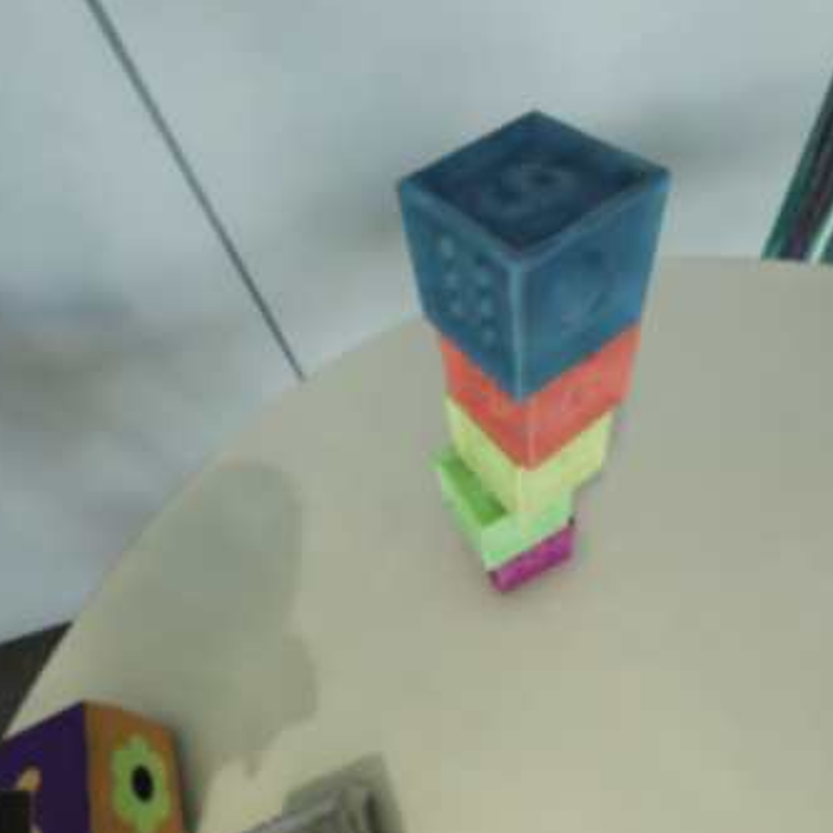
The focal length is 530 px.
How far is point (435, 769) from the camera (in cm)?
29.1
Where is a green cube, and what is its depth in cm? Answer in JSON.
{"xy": [492, 534], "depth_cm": 27.3}
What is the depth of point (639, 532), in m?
0.35
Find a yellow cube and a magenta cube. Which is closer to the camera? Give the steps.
Yellow cube: at (552, 485), depth: about 25.3 cm
Magenta cube: at (527, 567), depth: about 33.7 cm
Comparison: 25.3 < 33.7
Closer to the camera: yellow cube
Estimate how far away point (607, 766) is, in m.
0.28
